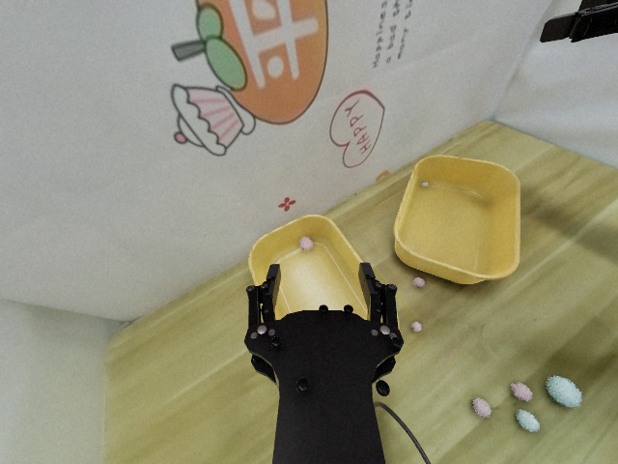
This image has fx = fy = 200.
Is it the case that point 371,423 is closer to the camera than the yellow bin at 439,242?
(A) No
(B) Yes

B

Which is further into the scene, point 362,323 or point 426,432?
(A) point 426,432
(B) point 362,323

A

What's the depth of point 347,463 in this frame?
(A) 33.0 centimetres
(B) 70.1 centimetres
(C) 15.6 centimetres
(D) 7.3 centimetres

D

